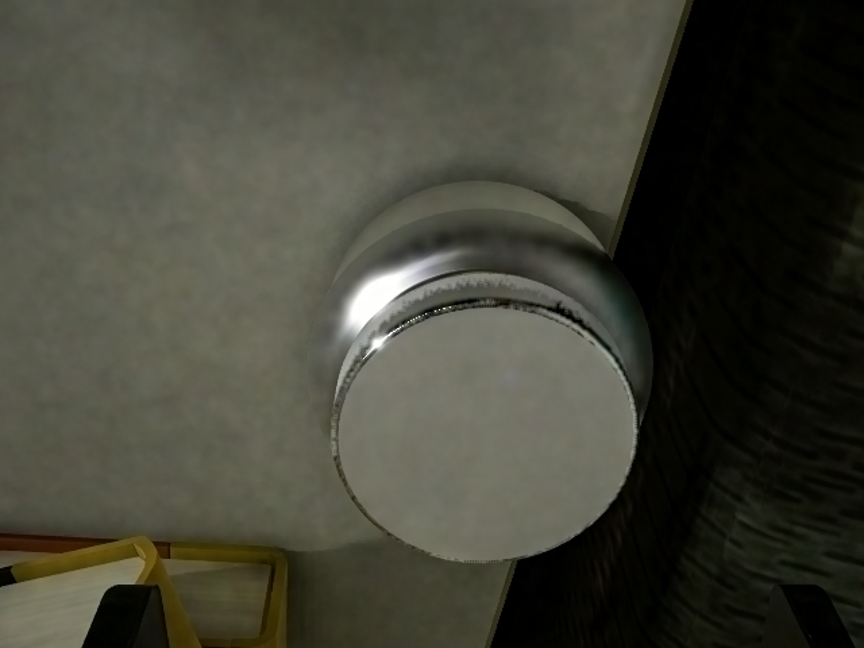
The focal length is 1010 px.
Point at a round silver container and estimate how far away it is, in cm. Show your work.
Position in the image: (488, 434)
Opposite edges: (331, 418), (639, 418)
Apparent size = 639 - 331 = 308 px
Physical size ~ 6.2 cm
Depth = focal length * physical size / apparent size = 1010 * 6.2 / 308 = 20.3 cm
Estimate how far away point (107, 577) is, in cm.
23.8
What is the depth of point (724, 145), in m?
0.41
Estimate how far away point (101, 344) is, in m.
0.27
